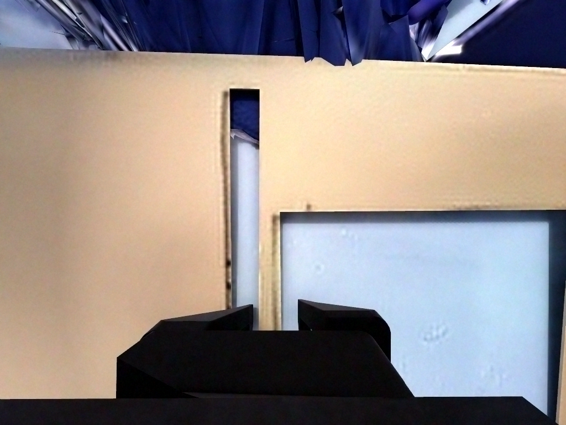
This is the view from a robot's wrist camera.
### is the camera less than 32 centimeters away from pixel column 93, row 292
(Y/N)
Y

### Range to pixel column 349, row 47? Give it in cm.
11.9 centimeters, roughly.

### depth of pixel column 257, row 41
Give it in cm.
11.9 centimeters, roughly.

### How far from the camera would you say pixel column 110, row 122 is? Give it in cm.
The camera is 12.5 centimeters from pixel column 110, row 122.

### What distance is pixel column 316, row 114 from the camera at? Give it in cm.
Pixel column 316, row 114 sits about 12.5 centimeters away.

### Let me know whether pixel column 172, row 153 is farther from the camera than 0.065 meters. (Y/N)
Y

